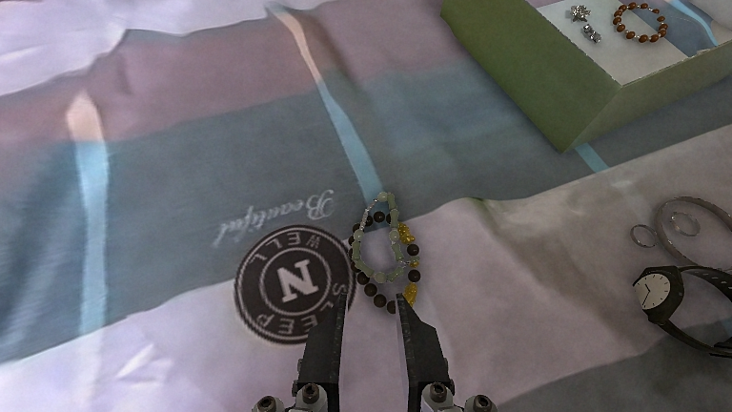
For a student exercise: find the displacement, in the gripper frame, from the fingertips to the silver bangle. [cm] right: 26.1, up: 1.6, forward: 9.6
Which side of the fingers is the brown bead bracelet seen at [628, 35] on, and how far over (cm)? right: 26.8
Before grasping the green bead bracelet seen at [396, 250], should you move the gripper right? Reply YES or NO. YES.
Determine whether the black band watch or pixel [597, 298] is closer to the gripper's fingertip. pixel [597, 298]
Figure out the distance from the fingertips to pixel [348, 93]. [cm] Just the number. 20.3
With a tolerance of 3.9 centimetres, is the gripper pointed at pixel [284, 293]? Reply YES or NO. NO.
In the wrist-mounted camera's picture, how far above or below the tool's aim does the brown bead bracelet seen at [628, 35] appear (cm)? up: 14.9
